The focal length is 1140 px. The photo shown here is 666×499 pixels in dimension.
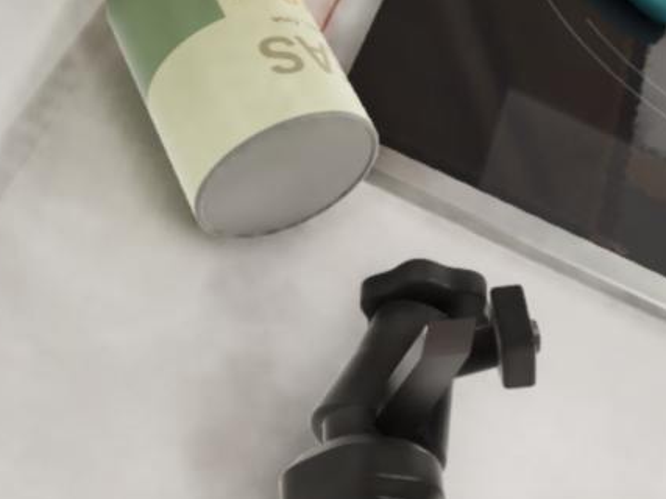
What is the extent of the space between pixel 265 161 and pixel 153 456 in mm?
62

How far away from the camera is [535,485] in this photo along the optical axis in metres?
0.241

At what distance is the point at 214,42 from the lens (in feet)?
0.757

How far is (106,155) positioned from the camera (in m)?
0.255

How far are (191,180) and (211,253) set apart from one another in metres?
0.024

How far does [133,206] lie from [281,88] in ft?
0.155

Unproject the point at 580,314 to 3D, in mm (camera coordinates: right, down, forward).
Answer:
(58, 15, 273)

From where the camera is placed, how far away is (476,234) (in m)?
0.277

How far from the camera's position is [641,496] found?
0.249 meters

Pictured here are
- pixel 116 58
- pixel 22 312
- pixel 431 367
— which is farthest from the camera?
pixel 116 58

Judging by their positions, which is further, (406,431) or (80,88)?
(80,88)

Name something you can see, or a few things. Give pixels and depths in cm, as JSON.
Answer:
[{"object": "can", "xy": [231, 152], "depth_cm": 22.1}]

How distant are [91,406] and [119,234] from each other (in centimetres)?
4.2

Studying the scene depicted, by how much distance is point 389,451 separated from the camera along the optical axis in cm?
18.7

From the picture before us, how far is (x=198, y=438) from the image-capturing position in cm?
22.2

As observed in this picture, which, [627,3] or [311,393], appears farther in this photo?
[627,3]

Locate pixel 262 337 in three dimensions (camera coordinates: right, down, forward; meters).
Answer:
(-0.015, 0.019, 0.240)

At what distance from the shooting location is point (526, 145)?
0.294 metres
